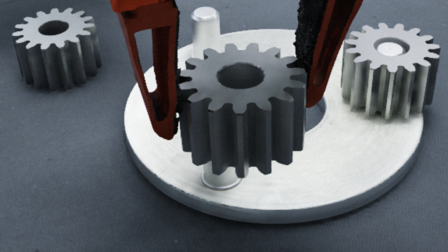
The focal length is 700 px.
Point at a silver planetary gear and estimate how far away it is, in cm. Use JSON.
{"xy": [222, 91], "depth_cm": 21.7}
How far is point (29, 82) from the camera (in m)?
0.36
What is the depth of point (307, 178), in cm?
28.5
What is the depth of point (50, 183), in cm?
30.1
